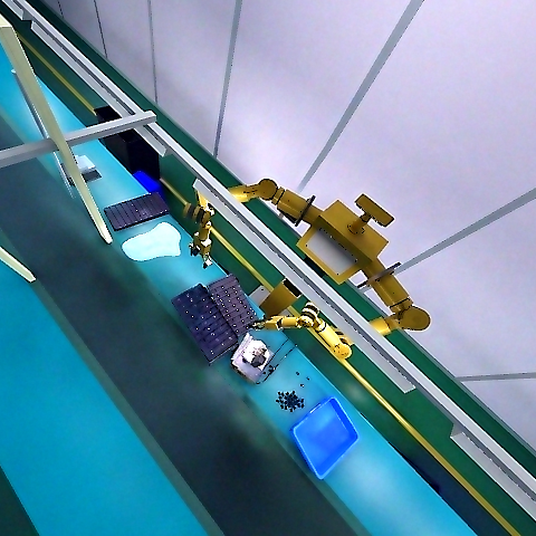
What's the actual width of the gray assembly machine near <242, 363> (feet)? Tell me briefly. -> About 0.6 ft.
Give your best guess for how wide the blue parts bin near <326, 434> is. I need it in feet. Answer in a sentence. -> I'd put it at 1.0 ft.
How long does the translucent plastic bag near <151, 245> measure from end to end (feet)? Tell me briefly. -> About 1.2 ft, I think.
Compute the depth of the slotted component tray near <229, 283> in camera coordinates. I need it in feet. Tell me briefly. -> 4.9 ft.
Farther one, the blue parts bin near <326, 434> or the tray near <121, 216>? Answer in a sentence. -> My answer is the tray.
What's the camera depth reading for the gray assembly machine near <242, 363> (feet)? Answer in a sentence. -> It's 4.0 ft away.
